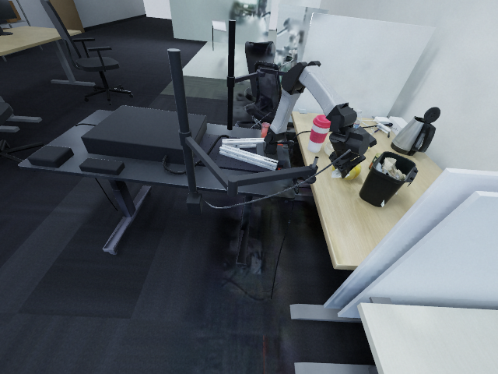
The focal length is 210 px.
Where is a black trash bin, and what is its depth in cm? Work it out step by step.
Pixel: (378, 187)
Edge pixels: (376, 206), (401, 155)
Size in the image = sqrt((401 - 376)^2 + (206 - 155)^2) = 57 px
True size ≈ 24.0 cm
Distance = focal length * true size / size in the image = 210 * 24.0 / 57 = 88.4 cm
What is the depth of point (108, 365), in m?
1.02
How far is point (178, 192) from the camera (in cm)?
189.8
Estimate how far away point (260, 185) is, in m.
0.97
